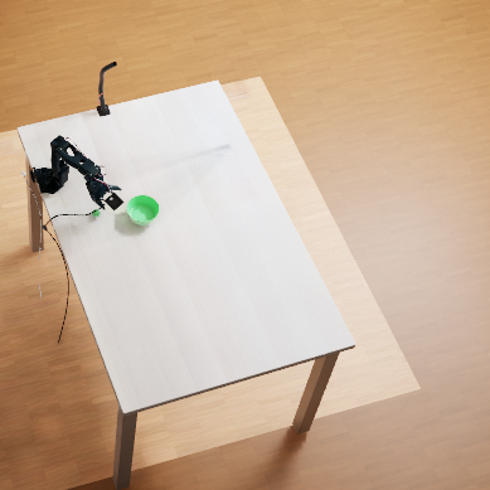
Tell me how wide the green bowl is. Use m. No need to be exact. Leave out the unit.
0.1
